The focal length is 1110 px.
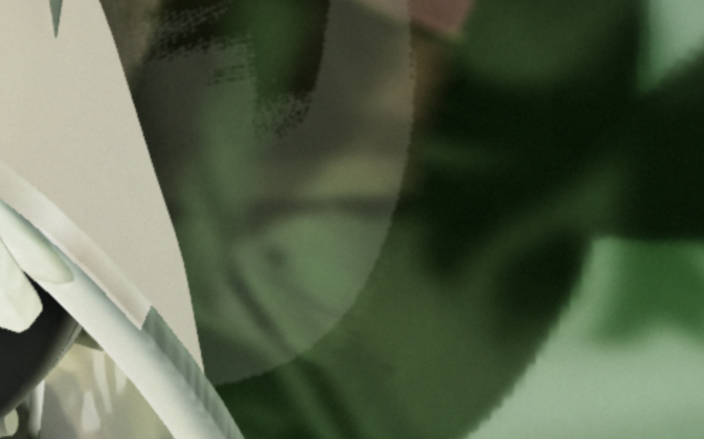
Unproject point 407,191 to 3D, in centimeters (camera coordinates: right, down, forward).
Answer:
(0.6, -0.3, 12.4)

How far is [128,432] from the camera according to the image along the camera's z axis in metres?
0.143

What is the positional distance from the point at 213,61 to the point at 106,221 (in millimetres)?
38

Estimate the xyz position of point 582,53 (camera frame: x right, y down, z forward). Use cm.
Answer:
(2.3, -1.6, 11.1)

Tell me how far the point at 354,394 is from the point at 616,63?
5.7cm

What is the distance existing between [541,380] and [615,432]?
12 mm

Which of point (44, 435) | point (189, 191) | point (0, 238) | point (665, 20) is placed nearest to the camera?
point (0, 238)

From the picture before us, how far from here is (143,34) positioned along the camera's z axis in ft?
0.387

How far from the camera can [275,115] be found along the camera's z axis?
0.121 meters

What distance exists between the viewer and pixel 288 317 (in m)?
0.139

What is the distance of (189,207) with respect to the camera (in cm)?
13.1

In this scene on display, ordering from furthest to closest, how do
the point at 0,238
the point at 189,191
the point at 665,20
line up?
the point at 189,191
the point at 665,20
the point at 0,238

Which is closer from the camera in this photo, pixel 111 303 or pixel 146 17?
pixel 111 303

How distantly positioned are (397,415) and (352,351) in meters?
0.012

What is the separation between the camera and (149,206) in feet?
0.327

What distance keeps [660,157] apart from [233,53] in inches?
1.80

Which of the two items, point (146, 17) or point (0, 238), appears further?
point (146, 17)

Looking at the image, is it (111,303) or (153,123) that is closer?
(111,303)

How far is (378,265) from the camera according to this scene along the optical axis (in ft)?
0.431

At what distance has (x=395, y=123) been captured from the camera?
119 mm

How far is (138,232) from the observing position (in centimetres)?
9.2

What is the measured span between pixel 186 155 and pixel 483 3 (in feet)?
0.127

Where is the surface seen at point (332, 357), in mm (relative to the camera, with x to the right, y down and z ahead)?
(-3, 18, 142)
